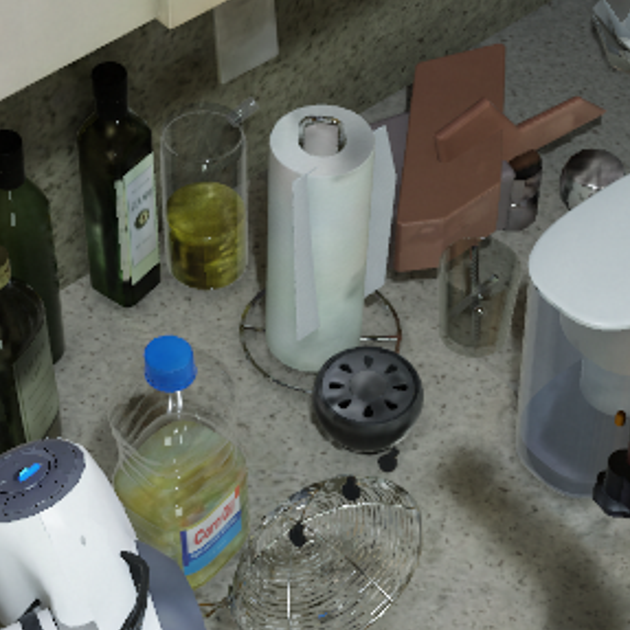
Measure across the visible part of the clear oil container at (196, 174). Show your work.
Actual size ≈ 7.7 cm
Edges: (162, 188), (245, 194)
Apparent size = √((245 − 162)² + (194 − 188)²) = 83 px
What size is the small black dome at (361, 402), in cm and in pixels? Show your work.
Actual size ≈ 9.9 cm
Edges: (329, 435), (405, 359)
Apparent size = √((405 − 329)² + (435 − 359)²) = 107 px
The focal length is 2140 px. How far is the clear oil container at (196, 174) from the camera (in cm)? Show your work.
Depth = focal length × actual size ÷ apparent size = 2140 × 7.7 ÷ 83 = 198.5 cm
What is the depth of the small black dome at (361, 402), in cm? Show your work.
Depth = focal length × actual size ÷ apparent size = 2140 × 9.9 ÷ 107 = 198.0 cm
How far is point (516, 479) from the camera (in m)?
1.872
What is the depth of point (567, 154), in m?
2.148
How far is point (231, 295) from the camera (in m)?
2.043
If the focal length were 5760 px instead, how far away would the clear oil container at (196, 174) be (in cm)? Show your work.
Depth = focal length × actual size ÷ apparent size = 5760 × 7.7 ÷ 83 = 534.4 cm
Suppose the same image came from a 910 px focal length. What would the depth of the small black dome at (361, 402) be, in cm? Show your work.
Depth = focal length × actual size ÷ apparent size = 910 × 9.9 ÷ 107 = 84.2 cm
